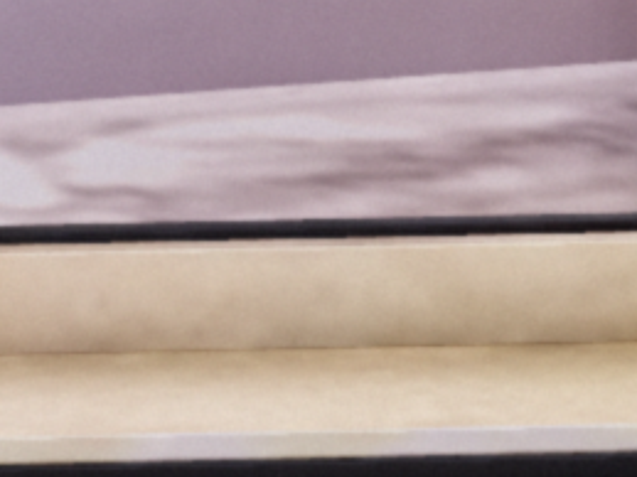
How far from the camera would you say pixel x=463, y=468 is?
About 77.3 cm
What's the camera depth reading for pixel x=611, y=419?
About 77.2 cm
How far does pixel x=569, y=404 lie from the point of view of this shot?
About 77.7 cm
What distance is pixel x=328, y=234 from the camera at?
About 79.2 cm
